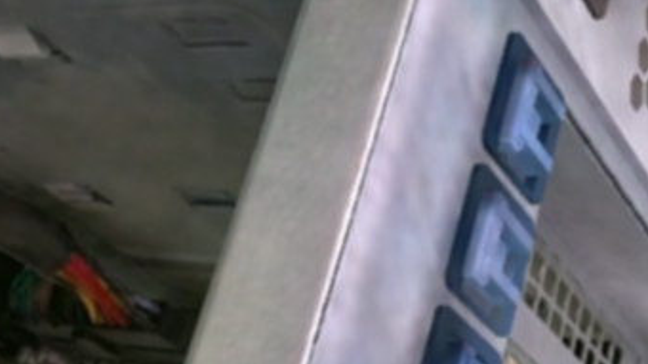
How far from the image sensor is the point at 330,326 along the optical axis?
0.485 feet

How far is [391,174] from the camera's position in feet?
0.518

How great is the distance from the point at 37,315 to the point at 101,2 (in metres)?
0.149

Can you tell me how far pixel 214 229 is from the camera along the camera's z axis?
310mm

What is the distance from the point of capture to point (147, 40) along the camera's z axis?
0.233m

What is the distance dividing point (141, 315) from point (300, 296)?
7.46 inches

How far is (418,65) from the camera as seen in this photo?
0.163 m

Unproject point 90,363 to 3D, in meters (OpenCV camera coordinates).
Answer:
(-0.064, 0.050, 0.368)

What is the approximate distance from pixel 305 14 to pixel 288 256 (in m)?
0.034

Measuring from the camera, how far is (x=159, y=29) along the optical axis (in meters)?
0.228

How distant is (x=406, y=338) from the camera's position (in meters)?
0.162

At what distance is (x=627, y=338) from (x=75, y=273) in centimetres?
13.2

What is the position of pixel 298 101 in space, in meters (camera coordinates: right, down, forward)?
(-0.003, -0.010, 0.162)

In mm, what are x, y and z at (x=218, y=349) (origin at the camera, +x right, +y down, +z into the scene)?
(-12, 19, 150)

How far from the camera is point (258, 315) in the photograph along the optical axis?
150 millimetres

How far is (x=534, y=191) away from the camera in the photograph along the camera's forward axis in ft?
0.618

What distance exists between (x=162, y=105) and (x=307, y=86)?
97mm
